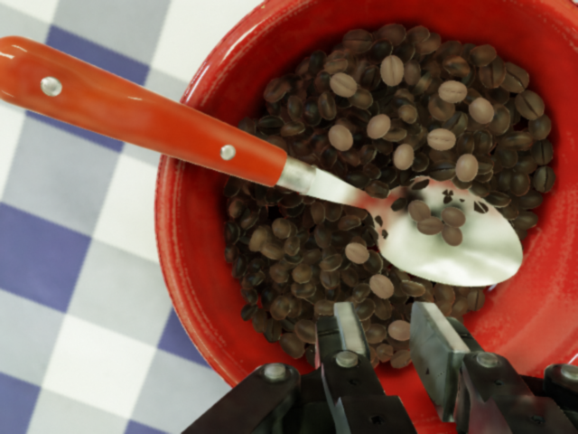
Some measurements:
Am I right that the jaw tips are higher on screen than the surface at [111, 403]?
yes
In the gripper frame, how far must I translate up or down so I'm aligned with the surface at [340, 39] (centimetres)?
up by 9.7
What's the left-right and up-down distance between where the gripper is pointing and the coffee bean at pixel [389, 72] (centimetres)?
right by 0.2, then up by 8.5
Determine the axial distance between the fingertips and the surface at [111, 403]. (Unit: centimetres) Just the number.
5.0
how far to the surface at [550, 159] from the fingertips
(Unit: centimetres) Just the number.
8.8
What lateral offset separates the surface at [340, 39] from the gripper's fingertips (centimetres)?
left by 1.3
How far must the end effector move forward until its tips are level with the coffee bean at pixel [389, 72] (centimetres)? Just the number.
1.7
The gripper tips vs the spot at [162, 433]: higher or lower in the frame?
higher
